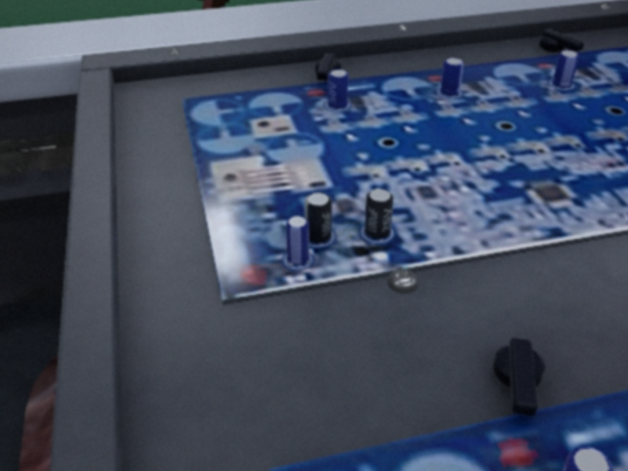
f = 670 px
[request] Tell me how far it is between pixel (x=129, y=235) and pixel (x=543, y=32). Answer in centimetres. Leave out the unit.
[reply] 17.2
[request] Tell me how far it is between pixel (x=478, y=39) and pixel (x=444, y=159). Answer in centimetres. Leave out the unit.
[reply] 8.9
[request] Tell me how far it is between pixel (x=483, y=131) and pixel (x=392, y=47). Answer in centimetres. Leave out the unit.
[reply] 6.4
[request] Guess how far pixel (x=543, y=32) is from the lens. Answer in centimetres. Leave out the unit.
[reply] 24.5
[request] Need depth of pixel (x=129, y=235) from the camera. Answer in centimetres. Leave out the unit.
[reply] 16.0
[request] So how far away from us is pixel (x=483, y=131) in this picture (centimetres)? Leave out the unit.
[reply] 19.6
[request] Say the depth of pixel (x=474, y=398). Answer in centimetres. Leave out the unit.
[reply] 12.3
